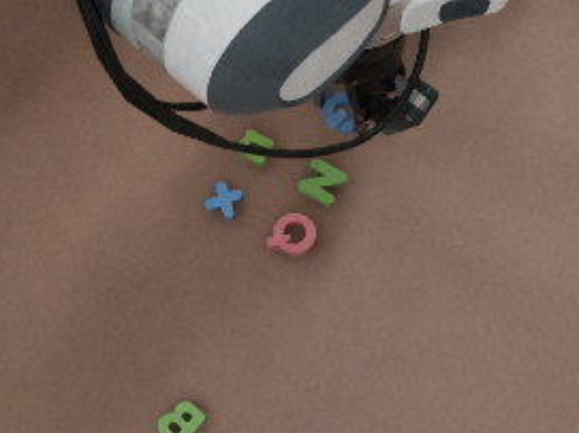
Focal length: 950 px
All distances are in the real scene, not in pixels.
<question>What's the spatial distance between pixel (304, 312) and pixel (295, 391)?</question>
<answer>Approx. 0.061 meters.</answer>
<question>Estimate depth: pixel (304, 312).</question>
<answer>Approx. 0.732 meters.</answer>
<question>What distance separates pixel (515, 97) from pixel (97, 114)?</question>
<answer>Approx. 0.341 meters.</answer>
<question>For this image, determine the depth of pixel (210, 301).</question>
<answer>Approx. 0.736 meters.</answer>
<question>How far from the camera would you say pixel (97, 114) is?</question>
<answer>Approx. 0.785 meters.</answer>
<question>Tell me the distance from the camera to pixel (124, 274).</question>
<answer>Approx. 0.745 meters.</answer>
